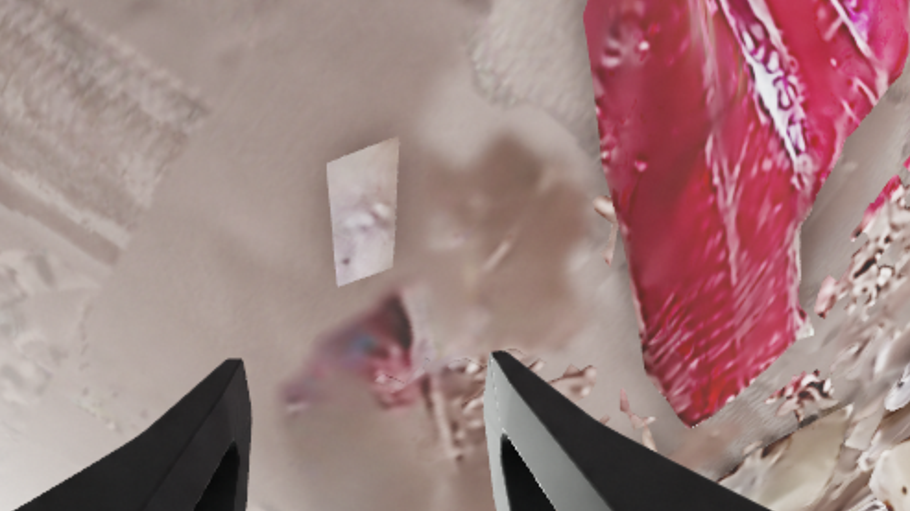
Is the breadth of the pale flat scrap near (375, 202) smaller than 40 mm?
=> Yep.
